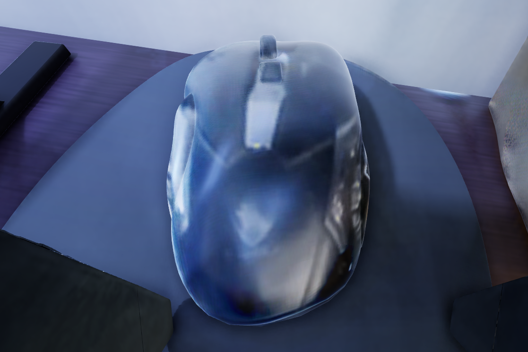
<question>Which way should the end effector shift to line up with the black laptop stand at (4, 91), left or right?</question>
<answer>Left.</answer>
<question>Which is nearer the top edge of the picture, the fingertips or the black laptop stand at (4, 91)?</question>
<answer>The black laptop stand at (4, 91).</answer>
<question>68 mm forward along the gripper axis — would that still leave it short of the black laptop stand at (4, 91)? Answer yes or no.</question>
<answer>No.</answer>
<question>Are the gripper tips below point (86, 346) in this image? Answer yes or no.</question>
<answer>No.</answer>
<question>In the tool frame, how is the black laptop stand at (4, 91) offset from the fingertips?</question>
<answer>Left: 142 mm, up: 73 mm and forward: 50 mm.</answer>
